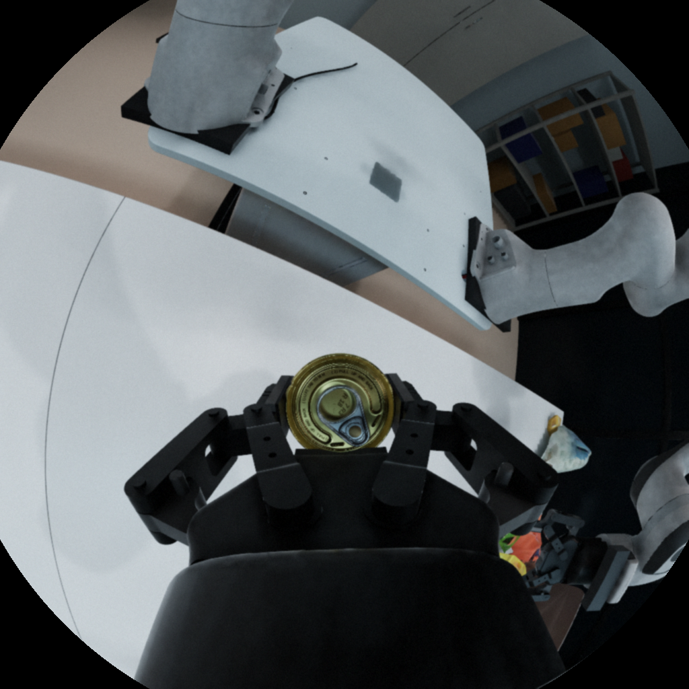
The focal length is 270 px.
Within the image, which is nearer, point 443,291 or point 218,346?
point 218,346

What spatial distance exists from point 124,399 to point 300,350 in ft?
0.61

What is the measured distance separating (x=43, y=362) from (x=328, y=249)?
62.2 centimetres

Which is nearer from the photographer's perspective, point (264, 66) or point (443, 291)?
point (264, 66)

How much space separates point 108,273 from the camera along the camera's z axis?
181mm

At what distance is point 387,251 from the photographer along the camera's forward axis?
1.219ft

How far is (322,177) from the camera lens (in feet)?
1.05

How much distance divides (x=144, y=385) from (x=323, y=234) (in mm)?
510

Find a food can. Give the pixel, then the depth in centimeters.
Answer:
(364,407), 13.0 centimeters

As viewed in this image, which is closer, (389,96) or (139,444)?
(139,444)

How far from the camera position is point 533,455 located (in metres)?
0.07

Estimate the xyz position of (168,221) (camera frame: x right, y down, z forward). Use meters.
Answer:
(-0.176, -0.122, 0.214)

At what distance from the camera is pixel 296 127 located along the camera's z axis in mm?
303

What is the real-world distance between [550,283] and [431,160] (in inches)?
13.70

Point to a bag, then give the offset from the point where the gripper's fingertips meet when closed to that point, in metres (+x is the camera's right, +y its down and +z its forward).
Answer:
[568,443], offset (0.741, 0.301, 0.492)

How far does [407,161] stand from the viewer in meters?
0.42

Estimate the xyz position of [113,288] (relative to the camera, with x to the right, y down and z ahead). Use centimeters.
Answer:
(-21.3, -5.2, 18.5)

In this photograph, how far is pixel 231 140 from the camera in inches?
9.18

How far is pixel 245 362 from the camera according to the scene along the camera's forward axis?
253 mm
